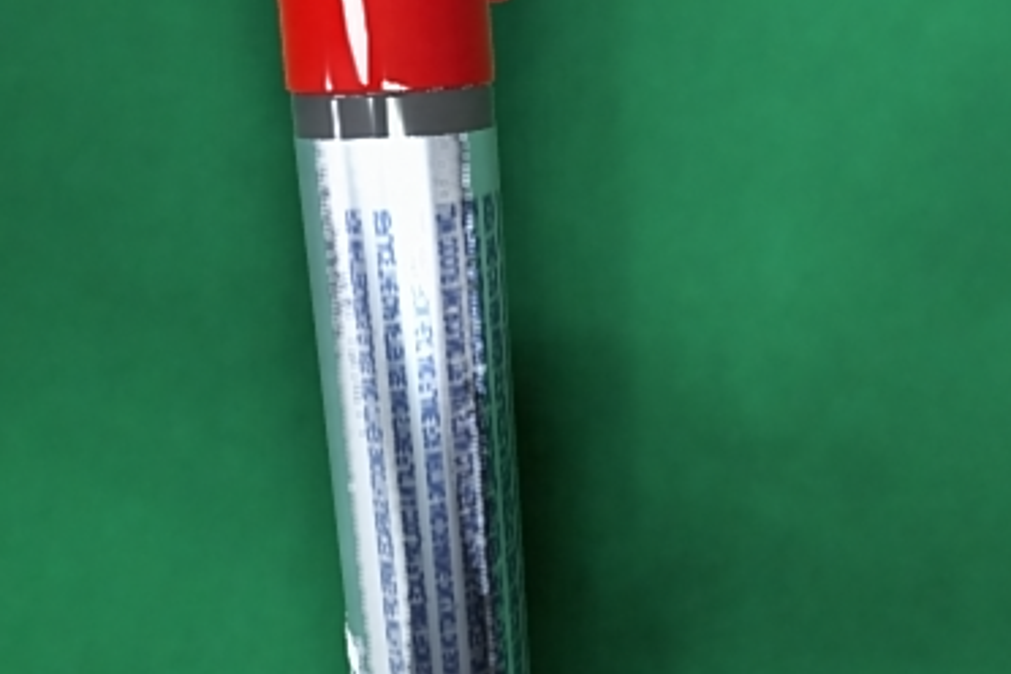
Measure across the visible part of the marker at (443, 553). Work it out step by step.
Real size ≈ 1.6 cm
Edge pixels: (339, 562), (521, 548)
Size in pixels = sqrt((521 - 339)^2 + (562 - 548)^2) = 183 px
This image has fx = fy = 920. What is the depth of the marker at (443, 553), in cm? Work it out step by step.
Distance = focal length * real size / size in pixels = 920 * 1.6 / 183 = 8.0 cm
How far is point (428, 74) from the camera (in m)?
0.072
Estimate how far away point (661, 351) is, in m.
0.095
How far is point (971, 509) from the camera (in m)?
0.101
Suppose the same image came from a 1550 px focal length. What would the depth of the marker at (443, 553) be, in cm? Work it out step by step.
Distance = focal length * real size / size in pixels = 1550 * 1.6 / 183 = 13.6 cm
